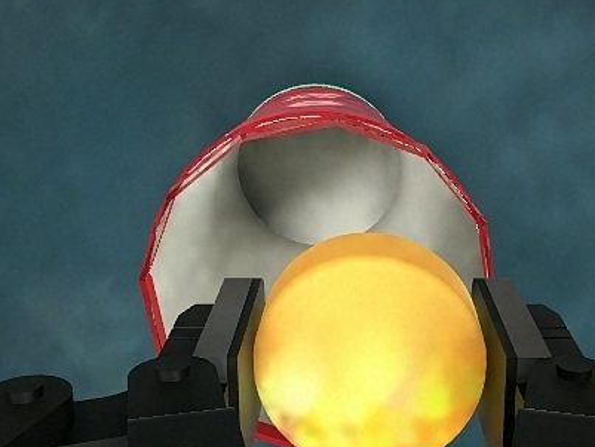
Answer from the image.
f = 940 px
Which one is closer to the lens, the spot at pixel (160, 363) or the spot at pixel (356, 334), in this image? -> spot at pixel (160, 363)
camera to the spot at pixel (460, 419) longer than camera to the spot at pixel (313, 132)? Reply YES or NO. -> NO
So how far away from us is the spot at pixel (431, 315) in this picture? [millimeters] Just the number. -> 150
How much is the distance from the spot at pixel (520, 354) to the spot at pixel (356, 334)? [millimeters] Just the number. -> 28
Give me the range from the camera to the spot at pixel (520, 354). [millimeters] Just the number. -> 134
